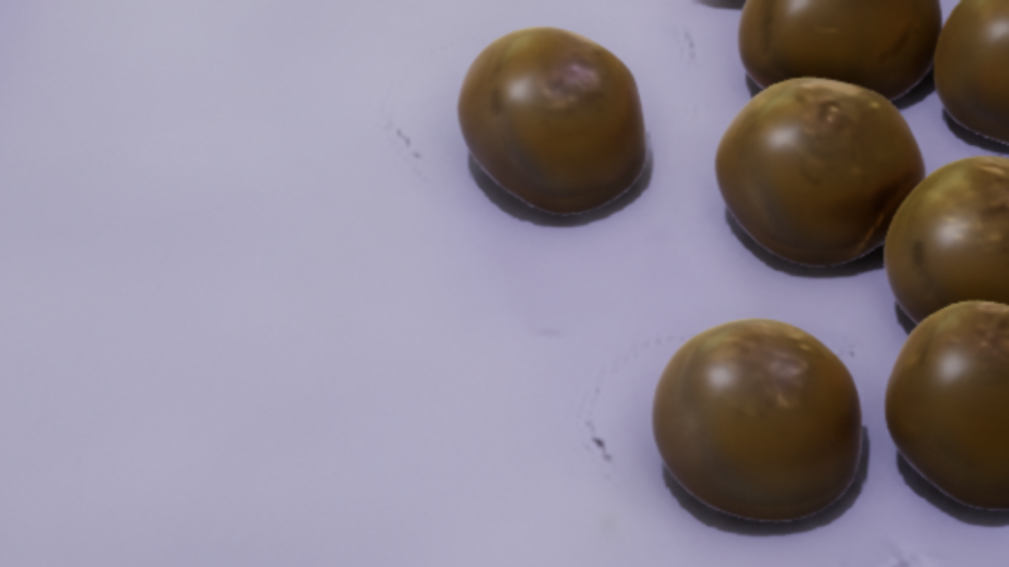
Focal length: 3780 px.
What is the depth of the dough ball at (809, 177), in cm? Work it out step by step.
Actual span ≈ 6.1 cm
Endpoints: (763, 248), (867, 89)
Span in the image = sqrt((867 - 763)^2 + (248 - 89)^2) = 190 px
Distance = focal length * actual span / span in the image = 3780 * 6.1 / 190 = 121.4 cm
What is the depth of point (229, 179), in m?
1.20
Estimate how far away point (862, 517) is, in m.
1.10
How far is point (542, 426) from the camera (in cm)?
112.6
